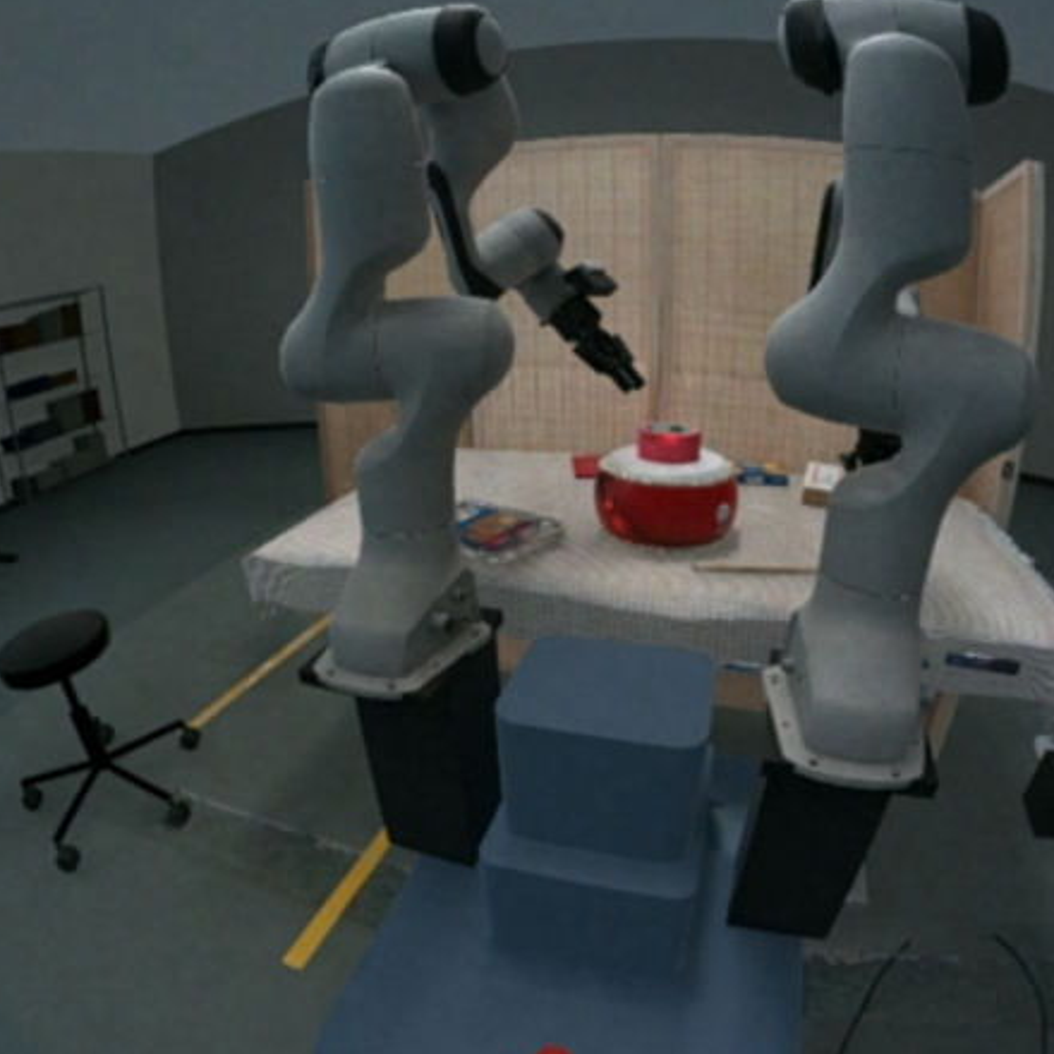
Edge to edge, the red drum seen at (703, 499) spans 0.135 meters.
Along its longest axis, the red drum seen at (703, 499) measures 0.229 meters.
